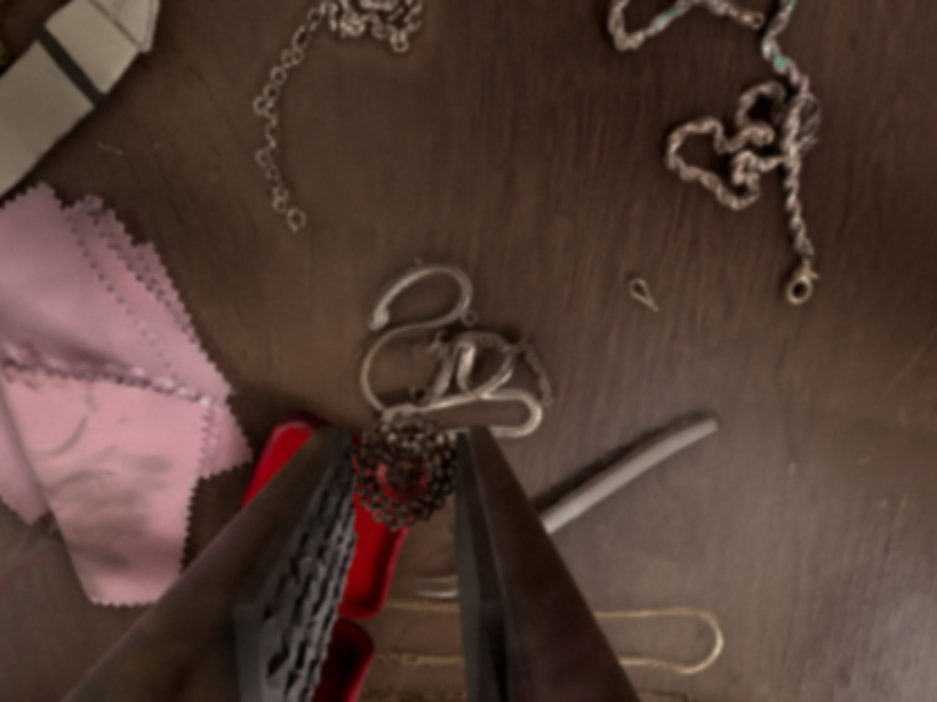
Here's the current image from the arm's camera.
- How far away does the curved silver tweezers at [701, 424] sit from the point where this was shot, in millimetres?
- It's 157 millimetres away.
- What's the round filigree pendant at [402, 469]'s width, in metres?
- 0.019 metres
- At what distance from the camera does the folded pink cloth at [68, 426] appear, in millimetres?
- Its depth is about 147 millimetres.
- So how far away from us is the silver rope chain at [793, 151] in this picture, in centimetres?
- It's about 13.7 centimetres away.
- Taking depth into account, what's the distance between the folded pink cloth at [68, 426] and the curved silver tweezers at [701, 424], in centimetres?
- Best guess: 20.0 centimetres.
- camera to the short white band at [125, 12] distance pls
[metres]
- The short white band at [125, 12] sits about 0.127 metres away.
